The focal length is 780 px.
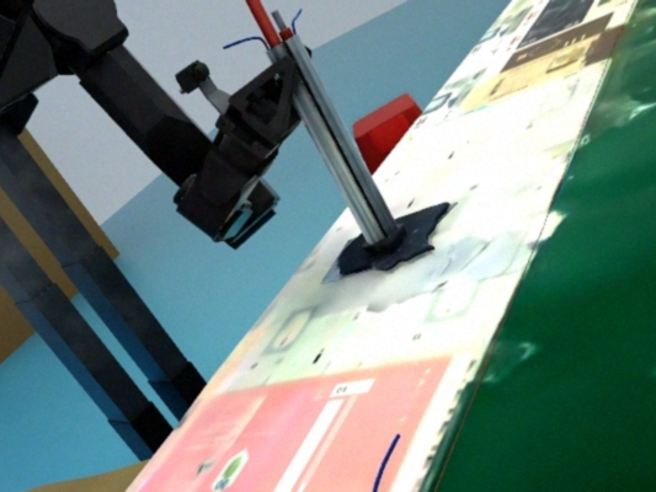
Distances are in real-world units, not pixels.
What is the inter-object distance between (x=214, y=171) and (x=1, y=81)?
362 millimetres

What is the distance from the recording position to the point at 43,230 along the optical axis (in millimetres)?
1212

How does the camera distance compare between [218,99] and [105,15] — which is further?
[105,15]

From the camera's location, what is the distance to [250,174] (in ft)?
2.881

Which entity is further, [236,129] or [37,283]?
[37,283]

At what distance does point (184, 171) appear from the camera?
47.00 inches

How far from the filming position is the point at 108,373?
121.2cm

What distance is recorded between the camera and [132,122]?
1.133 meters

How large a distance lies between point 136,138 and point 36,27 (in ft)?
0.655

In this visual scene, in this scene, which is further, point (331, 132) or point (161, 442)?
point (161, 442)

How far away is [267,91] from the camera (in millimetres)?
868

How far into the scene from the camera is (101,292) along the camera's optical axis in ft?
4.005

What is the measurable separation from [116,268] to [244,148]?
476mm

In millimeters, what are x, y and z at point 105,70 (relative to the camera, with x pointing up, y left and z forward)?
(251, 319, 1119)

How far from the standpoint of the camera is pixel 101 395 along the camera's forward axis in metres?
1.225

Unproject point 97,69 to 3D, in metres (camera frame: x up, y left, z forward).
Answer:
(0.253, 0.329, 1.117)

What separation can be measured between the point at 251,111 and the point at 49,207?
19.82 inches

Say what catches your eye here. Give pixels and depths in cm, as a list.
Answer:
- silver grooved bar [323,116]: 82.0 cm
